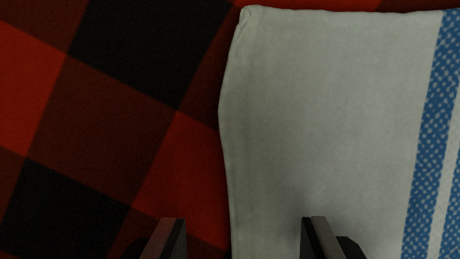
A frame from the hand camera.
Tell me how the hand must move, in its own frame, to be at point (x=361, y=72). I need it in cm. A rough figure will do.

4 cm right, 5 cm up and 1 cm forward

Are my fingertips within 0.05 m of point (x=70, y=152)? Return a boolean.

false

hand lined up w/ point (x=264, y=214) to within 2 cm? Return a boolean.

true

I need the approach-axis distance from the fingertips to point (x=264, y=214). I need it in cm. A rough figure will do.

1 cm

